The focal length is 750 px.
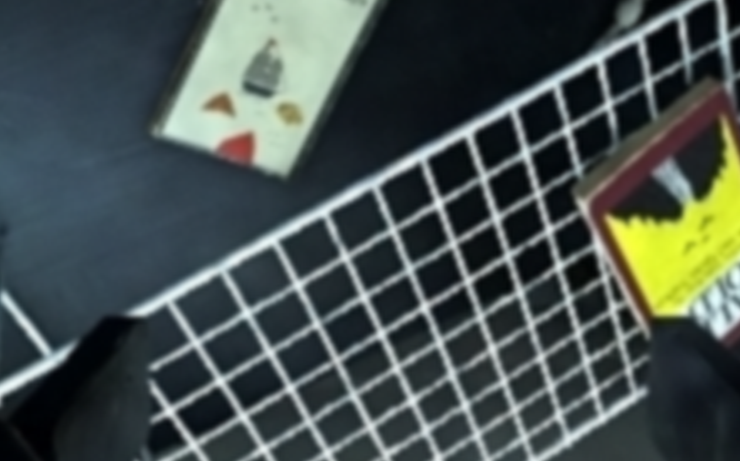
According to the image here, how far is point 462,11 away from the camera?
21.38 inches

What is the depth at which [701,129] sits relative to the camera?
40.3cm

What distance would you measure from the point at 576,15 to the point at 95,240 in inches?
15.93

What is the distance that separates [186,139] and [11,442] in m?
0.424

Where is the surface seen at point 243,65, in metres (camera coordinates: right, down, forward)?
(-0.083, -0.111, 0.482)

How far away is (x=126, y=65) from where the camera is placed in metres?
0.467

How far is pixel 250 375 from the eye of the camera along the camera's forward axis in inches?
24.68

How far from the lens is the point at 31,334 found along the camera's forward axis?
0.525m

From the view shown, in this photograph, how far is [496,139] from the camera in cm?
61.3

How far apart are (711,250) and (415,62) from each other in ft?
0.781

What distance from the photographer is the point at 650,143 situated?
39.4 cm

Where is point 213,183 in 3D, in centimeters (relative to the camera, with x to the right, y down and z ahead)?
(-11.1, -3.6, 53.1)

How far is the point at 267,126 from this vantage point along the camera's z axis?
1.666ft

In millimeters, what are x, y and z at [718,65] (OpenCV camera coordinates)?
(322, -154, 674)

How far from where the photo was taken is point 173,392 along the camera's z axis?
604 millimetres

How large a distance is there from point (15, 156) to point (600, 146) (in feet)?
1.550
